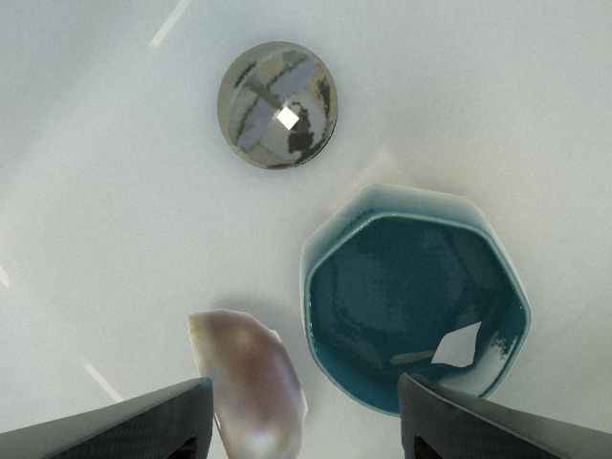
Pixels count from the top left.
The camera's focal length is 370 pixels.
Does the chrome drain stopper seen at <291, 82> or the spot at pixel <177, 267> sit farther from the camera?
spot at pixel <177, 267>
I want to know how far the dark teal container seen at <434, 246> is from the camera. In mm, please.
194
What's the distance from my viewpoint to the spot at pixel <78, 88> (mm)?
206
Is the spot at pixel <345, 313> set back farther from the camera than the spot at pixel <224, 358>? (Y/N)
Y
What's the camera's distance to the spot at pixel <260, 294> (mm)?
220
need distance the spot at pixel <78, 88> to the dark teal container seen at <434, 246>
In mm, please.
215
